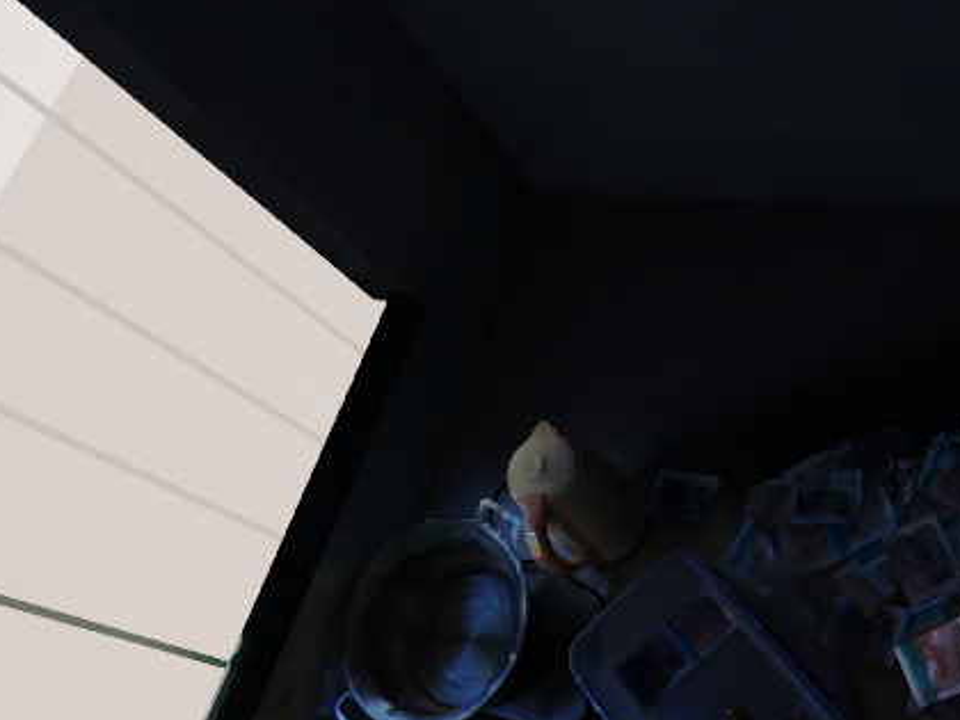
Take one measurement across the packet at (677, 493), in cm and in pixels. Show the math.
Real span ≈ 10.0 cm
Endpoints: (654, 490), (713, 499)
Span in the image = √((713 - 654)² + (499 - 490)²) = 60 px
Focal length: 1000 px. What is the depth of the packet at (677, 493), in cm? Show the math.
Distance from the camera = focal length · real span / span in the image = 1000 · 10.0 / 60 = 166.7 cm
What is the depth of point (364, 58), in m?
1.577
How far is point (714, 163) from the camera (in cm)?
174.3
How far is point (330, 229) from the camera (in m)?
1.562
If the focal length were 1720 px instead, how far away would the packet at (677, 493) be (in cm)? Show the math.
Distance from the camera = focal length · real span / span in the image = 1720 · 10.0 / 60 = 286.7 cm
